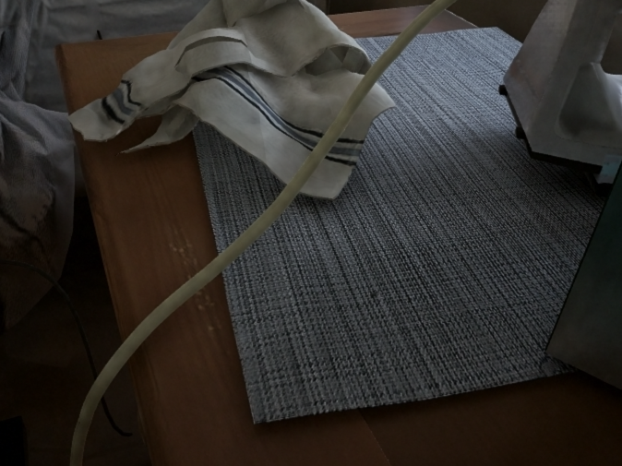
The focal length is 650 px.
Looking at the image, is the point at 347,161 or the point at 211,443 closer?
the point at 211,443

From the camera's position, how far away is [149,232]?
373 millimetres

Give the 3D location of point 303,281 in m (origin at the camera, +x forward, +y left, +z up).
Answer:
(0.336, 0.004, -0.025)

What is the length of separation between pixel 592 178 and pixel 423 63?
22.9 centimetres

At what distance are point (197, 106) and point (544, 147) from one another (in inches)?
8.59

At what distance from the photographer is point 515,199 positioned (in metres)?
0.410

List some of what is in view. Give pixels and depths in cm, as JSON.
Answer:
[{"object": "white towel", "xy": [290, 89], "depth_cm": 45.4}, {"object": "iron power cord", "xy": [434, 9], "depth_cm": 31.2}]

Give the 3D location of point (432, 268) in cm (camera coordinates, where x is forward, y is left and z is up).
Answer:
(35.1, -6.5, -1.9)

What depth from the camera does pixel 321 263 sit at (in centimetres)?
35.1

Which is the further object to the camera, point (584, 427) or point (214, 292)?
point (214, 292)

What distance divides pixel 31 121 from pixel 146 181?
47.1cm

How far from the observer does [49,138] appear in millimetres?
824

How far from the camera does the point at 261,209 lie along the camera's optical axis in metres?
0.391

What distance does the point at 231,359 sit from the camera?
0.964 feet

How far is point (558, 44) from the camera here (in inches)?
15.32

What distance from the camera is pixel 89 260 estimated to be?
1.339 meters

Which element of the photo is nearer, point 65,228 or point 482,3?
point 482,3

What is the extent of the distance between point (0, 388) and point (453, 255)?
0.943 metres
